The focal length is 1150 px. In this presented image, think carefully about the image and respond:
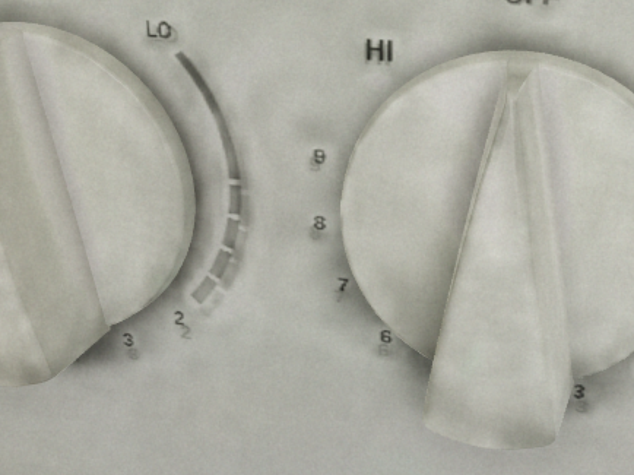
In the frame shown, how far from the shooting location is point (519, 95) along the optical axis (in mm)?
138

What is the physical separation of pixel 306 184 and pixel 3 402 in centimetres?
7.2

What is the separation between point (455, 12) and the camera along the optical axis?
0.154 meters

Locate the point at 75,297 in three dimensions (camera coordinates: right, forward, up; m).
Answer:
(-0.036, 0.175, -0.009)

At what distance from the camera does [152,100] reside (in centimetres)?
16.7

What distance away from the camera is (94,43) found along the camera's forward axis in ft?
0.560

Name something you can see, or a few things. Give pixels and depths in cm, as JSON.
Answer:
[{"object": "stove knob", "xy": [538, 279], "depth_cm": 14.1}]

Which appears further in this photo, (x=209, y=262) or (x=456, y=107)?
(x=209, y=262)

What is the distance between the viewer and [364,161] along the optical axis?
0.159m

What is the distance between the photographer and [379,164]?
0.521ft

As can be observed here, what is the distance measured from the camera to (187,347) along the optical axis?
0.189m

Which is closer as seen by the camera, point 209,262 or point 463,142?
point 463,142

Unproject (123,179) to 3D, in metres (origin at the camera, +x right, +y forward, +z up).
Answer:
(-0.028, 0.171, 0.009)

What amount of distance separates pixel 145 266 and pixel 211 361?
22 millimetres

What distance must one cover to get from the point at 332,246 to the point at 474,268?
3.7cm

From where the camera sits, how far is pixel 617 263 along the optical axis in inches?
6.10

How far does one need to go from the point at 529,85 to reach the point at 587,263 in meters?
0.028
